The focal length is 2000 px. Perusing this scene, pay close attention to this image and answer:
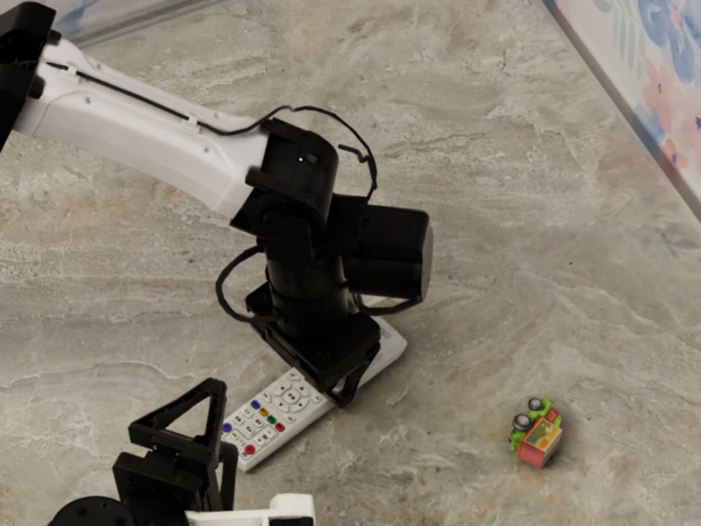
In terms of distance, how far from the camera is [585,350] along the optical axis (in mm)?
1724

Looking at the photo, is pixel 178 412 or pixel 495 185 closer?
pixel 178 412

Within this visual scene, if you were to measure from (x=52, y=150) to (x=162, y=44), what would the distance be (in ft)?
0.552

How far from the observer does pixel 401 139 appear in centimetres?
188.5

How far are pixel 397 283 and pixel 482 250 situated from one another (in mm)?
285

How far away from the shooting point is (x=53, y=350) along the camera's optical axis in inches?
68.77

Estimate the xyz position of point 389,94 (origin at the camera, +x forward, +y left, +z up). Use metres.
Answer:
(1.922, -0.037, 0.162)

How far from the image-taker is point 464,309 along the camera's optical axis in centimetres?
175.7

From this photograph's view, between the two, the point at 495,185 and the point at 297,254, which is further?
the point at 495,185

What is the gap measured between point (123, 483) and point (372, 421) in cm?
33.4

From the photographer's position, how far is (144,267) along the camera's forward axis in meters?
1.801

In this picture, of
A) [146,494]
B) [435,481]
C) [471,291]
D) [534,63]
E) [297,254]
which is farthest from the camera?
[534,63]

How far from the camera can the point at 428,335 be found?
1741mm

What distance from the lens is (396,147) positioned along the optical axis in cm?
187.9

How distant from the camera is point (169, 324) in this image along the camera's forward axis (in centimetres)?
175.9

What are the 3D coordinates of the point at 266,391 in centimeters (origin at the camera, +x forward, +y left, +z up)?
(168.7, 7.1, -10.8)

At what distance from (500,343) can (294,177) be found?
13.32 inches

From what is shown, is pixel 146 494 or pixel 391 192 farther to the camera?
pixel 391 192

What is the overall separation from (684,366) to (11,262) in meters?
0.608

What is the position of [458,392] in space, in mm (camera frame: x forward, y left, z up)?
(1702, -92, -111)

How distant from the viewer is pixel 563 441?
166.7 centimetres

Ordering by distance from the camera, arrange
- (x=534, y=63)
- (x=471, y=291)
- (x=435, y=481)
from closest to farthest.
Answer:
(x=435, y=481) < (x=471, y=291) < (x=534, y=63)

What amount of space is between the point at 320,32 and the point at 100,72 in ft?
1.832
